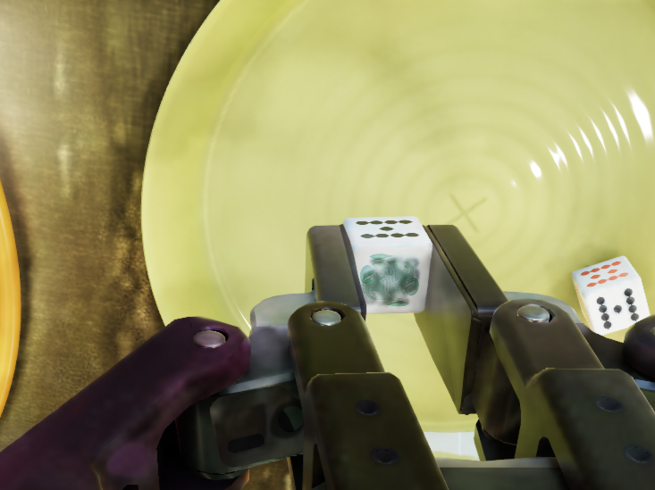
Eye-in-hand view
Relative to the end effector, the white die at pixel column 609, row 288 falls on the right.
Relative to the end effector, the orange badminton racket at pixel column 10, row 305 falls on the left.
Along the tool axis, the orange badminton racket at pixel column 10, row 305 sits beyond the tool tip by 6.6 cm.
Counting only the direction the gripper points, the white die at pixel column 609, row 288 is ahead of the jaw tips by 5.2 cm.
